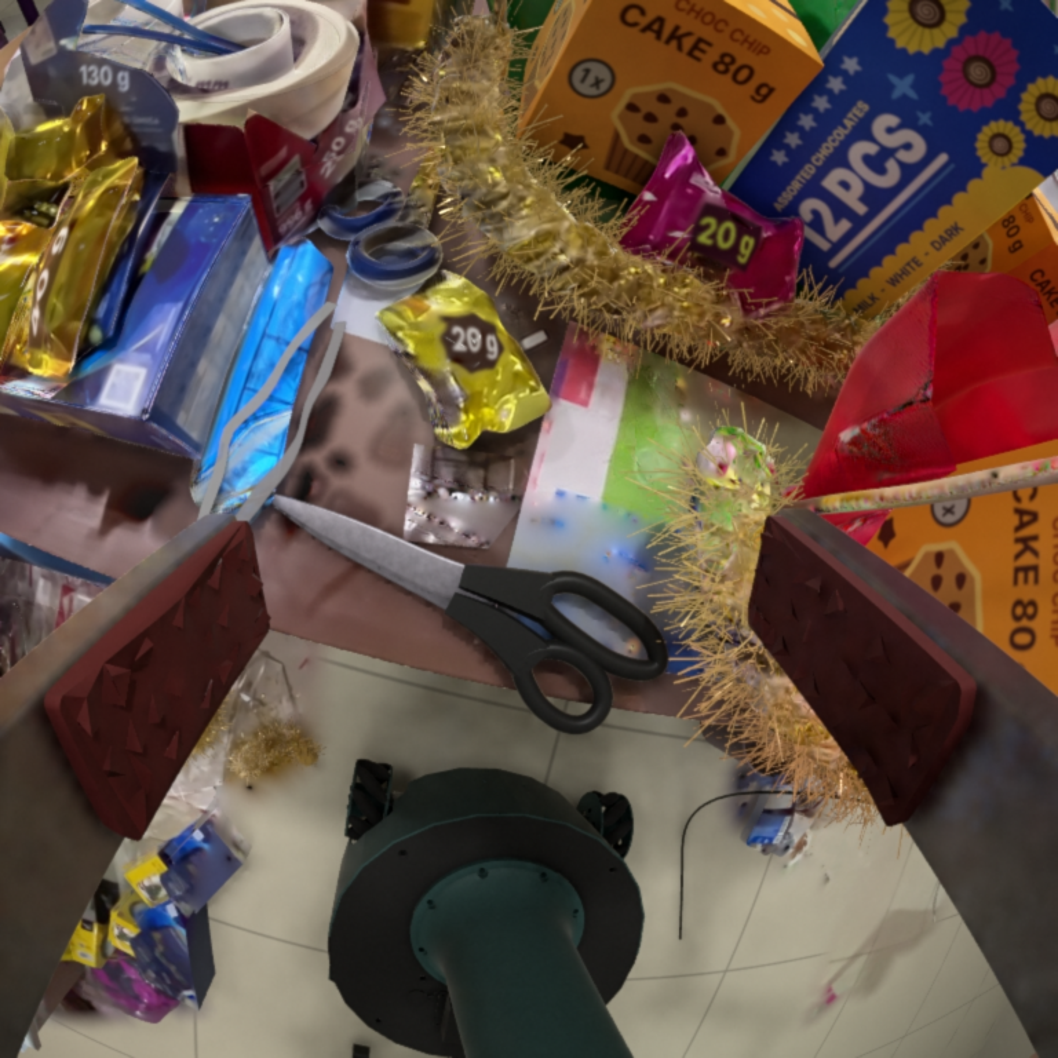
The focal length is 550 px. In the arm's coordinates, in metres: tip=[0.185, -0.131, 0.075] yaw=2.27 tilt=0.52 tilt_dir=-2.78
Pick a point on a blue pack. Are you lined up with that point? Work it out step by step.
Blue pack: at (269, 331)
Going straight down, the gripper lands at: (436, 589)
Offset right in the picture ≈ -0.078 m
Offset up in the picture ≈ 0.110 m
Picture right, in the arm's axes = (cos(yaw), sin(yaw)) = (cos(2.27), sin(2.27)) = (-0.644, 0.765)
Picture up, in the arm's axes = (-sin(yaw), cos(yaw)) = (-0.765, -0.644)
Move = offset right × picture right + offset up × picture up = -0.078 × (-0.644, 0.765) + 0.110 × (-0.765, -0.644) = (-0.034, -0.131) m
New position = tip + move = (0.185, -0.131) + (-0.034, -0.131) = (0.151, -0.262) m
Distance to move = √((-0.034)² + (-0.131)²) = 0.135 m
Lined up (within 0.02 m)? 0.135 ≥ 0.02, so no
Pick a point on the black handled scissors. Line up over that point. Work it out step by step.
Black handled scissors: at (475, 597)
Going straight down, the gripper lands at: (436, 589)
Offset right in the picture ≈ 0.016 m
Offset up in the picture ≈ -0.003 m
Picture right, in the arm's axes = (cos(yaw), sin(yaw)) = (cos(2.27), sin(2.27)) = (-0.644, 0.765)
Picture up, in the arm's axes = (-sin(yaw), cos(yaw)) = (-0.765, -0.644)
Move = offset right × picture right + offset up × picture up = 0.016 × (-0.644, 0.765) + (-0.003) × (-0.765, -0.644) = (-0.008, 0.014) m
New position = tip + move = (0.185, -0.131) + (-0.008, 0.014) = (0.177, -0.117) m
Distance to move = √((-0.008)² + 0.014²) = 0.016 m
Lined up already (within 0.02 m)? 0.016 < 0.02, so yes
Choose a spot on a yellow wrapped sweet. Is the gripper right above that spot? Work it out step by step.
Yellow wrapped sweet: at (456, 358)
Going straight down, the gripper lands at: (436, 589)
Offset right in the picture ≈ 0.005 m
Offset up in the picture ≈ 0.091 m
Picture right, in the arm's axes = (cos(yaw), sin(yaw)) = (cos(2.27), sin(2.27)) = (-0.644, 0.765)
Picture up, in the arm's axes = (-sin(yaw), cos(yaw)) = (-0.765, -0.644)
Move = offset right × picture right + offset up × picture up = 0.005 × (-0.644, 0.765) + 0.091 × (-0.765, -0.644) = (-0.073, -0.055) m
New position = tip + move = (0.185, -0.131) + (-0.073, -0.055) = (0.112, -0.186) m
Distance to move = √((-0.073)² + (-0.055)²) = 0.091 m
Lined up (within 0.02 m)? 0.091 ≥ 0.02, so no
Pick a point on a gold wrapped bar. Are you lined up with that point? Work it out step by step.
Gold wrapped bar: at (54, 295)
Going straight down, the gripper lands at: (436, 589)
Offset right in the picture ≈ -0.142 m
Offset up in the picture ≈ 0.092 m
Picture right, in the arm's axes = (cos(yaw), sin(yaw)) = (cos(2.27), sin(2.27)) = (-0.644, 0.765)
Picture up, in the arm's axes = (-sin(yaw), cos(yaw)) = (-0.765, -0.644)
Move = offset right × picture right + offset up × picture up = -0.142 × (-0.644, 0.765) + 0.092 × (-0.765, -0.644) = (0.021, -0.168) m
New position = tip + move = (0.185, -0.131) + (0.021, -0.168) = (0.206, -0.299) m
Distance to move = √(0.021² + (-0.168)²) = 0.169 m
Lined up (within 0.02 m)? 0.169 ≥ 0.02, so no
